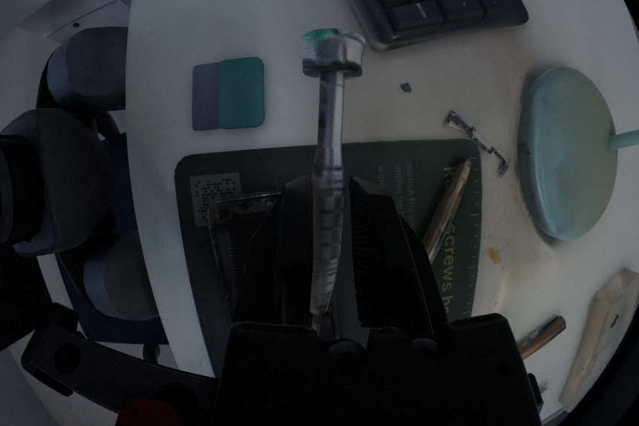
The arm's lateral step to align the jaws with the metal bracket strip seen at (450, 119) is 8cm to the right.
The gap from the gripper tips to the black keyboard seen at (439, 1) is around 14cm.
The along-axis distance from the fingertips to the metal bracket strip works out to 7cm.
